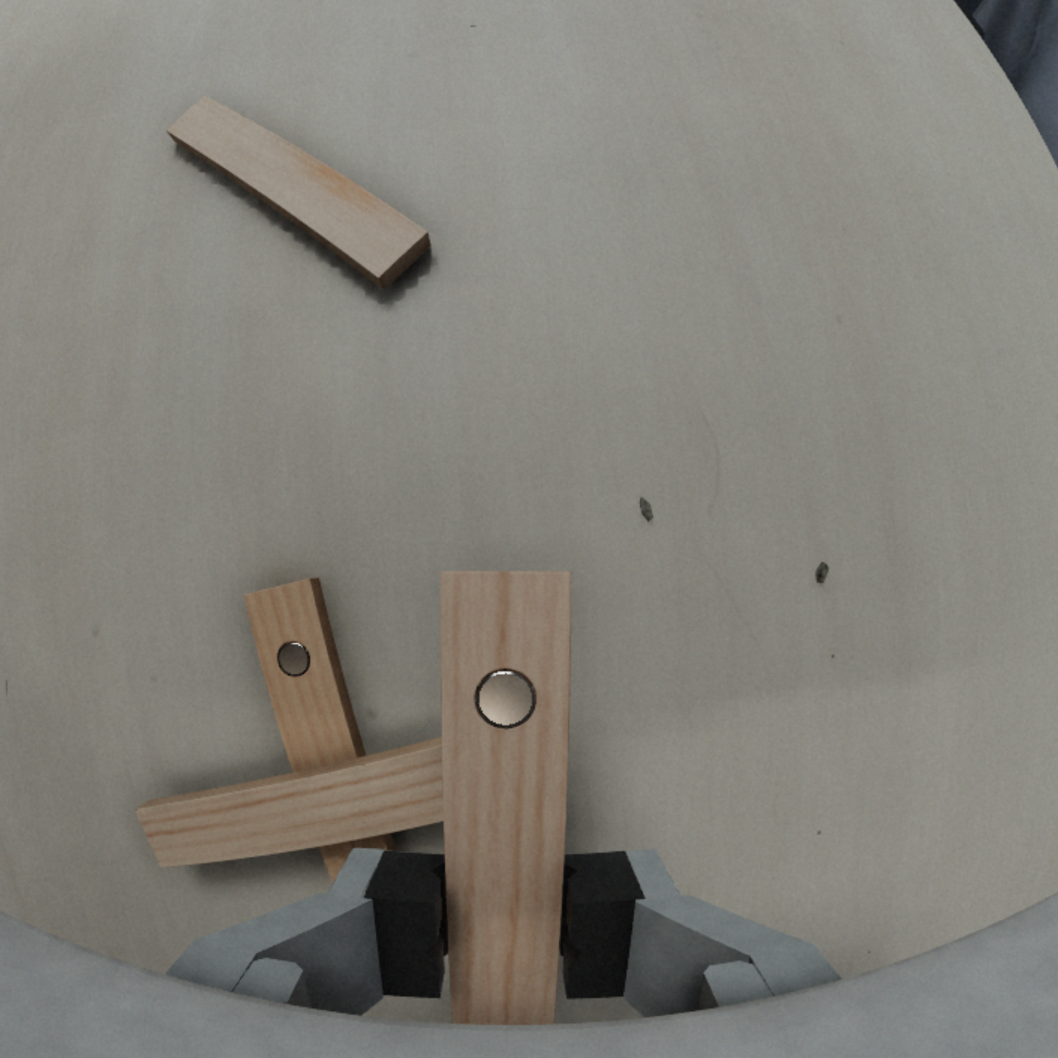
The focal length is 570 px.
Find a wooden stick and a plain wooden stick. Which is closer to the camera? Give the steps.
Wooden stick: pixel (489, 971), depth ~ 7.6 cm
Plain wooden stick: pixel (257, 161), depth ~ 12.5 cm
Compare the depths: 7.6 < 12.5
Answer: wooden stick
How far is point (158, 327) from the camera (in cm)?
13.3
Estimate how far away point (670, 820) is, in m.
0.133
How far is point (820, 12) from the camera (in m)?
0.130
